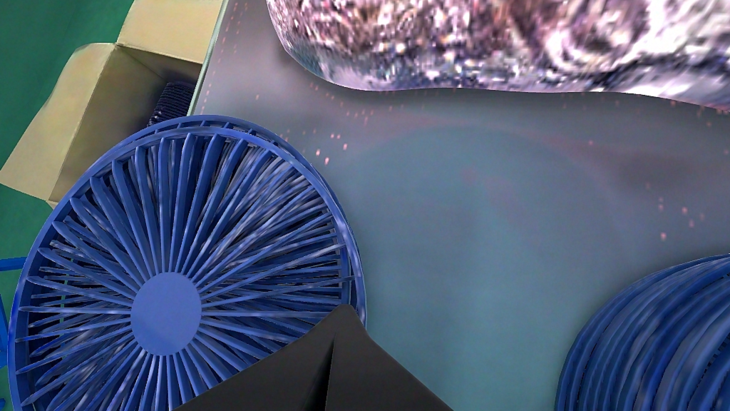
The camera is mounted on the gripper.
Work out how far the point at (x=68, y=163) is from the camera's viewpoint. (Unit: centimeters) 67.2cm
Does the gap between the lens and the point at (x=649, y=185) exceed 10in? Nope
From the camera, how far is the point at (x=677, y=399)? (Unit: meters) 0.078m
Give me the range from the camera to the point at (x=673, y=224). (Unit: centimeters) 12.3cm
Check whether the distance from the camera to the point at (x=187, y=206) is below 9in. Yep
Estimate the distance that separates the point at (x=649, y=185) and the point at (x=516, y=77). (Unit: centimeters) 7.4cm
